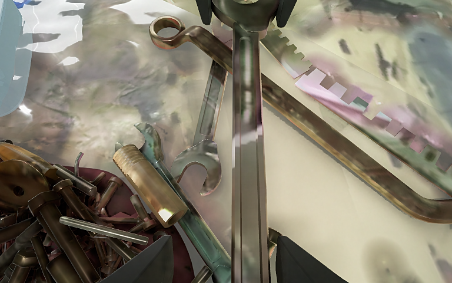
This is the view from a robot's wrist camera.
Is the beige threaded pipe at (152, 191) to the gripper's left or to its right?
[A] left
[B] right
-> A
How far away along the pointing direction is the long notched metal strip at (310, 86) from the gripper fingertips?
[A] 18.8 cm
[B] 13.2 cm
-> B
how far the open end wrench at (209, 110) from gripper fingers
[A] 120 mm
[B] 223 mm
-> A
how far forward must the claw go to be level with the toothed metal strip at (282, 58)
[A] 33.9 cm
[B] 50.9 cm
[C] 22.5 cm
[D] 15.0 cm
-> D
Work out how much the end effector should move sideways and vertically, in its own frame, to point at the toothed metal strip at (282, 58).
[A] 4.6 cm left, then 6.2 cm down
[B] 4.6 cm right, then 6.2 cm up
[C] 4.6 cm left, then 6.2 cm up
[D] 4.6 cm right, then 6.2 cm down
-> B
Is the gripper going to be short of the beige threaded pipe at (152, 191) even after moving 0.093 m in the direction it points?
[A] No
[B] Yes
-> A
